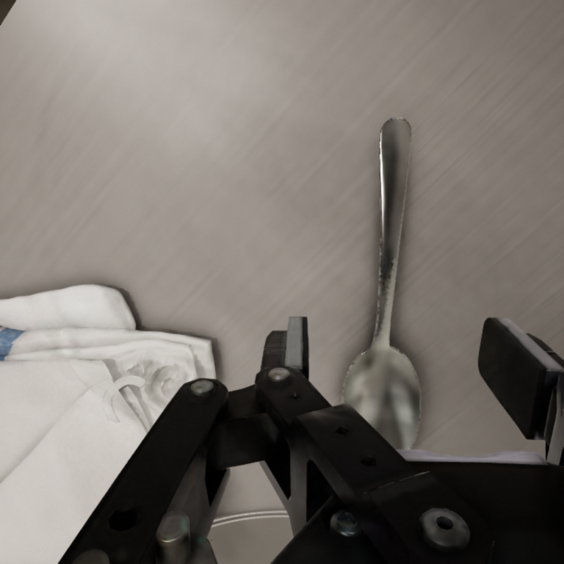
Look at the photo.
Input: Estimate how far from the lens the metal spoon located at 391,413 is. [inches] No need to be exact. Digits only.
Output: 10
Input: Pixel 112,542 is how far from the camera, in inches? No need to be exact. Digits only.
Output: 3
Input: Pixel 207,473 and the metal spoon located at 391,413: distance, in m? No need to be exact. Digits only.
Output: 0.16
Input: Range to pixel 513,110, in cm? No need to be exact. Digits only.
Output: 21
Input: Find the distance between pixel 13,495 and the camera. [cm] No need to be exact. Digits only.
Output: 24
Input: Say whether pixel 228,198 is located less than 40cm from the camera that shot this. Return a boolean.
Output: true
